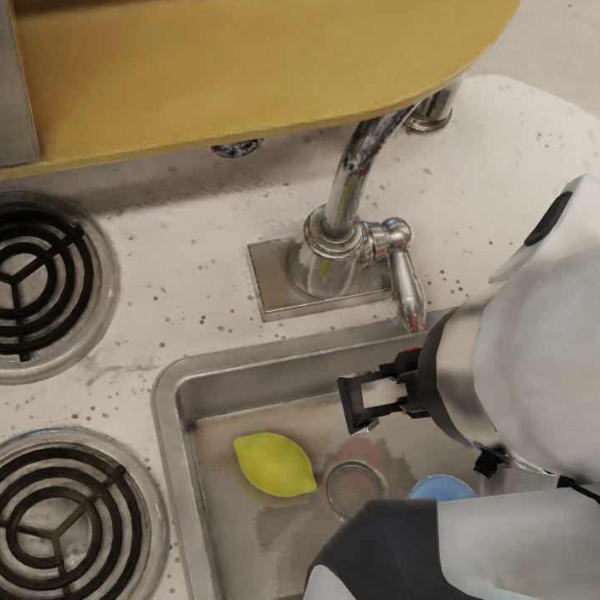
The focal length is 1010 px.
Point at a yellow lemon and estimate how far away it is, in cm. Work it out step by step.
Pixel: (270, 465)
Edge pixels: (265, 432), (284, 496)
Span in pixels = √((284 − 265)² + (496 − 432)²) = 67 px
Physical span ≈ 4.4 cm
Depth = focal length × physical span ÷ span in pixels = 1010 × 4.4 ÷ 67 = 66.3 cm
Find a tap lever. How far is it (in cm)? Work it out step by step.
Pixel: (400, 233)
Edge pixels: (387, 217), (414, 333)
Span in pixels = √((414 − 387)² + (333 − 217)²) = 119 px
Physical span ≈ 7.6 cm
Depth = focal length × physical span ÷ span in pixels = 1010 × 7.6 ÷ 119 = 64.5 cm
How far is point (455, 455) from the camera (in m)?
0.708
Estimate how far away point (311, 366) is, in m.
0.674
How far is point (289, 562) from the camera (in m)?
0.671
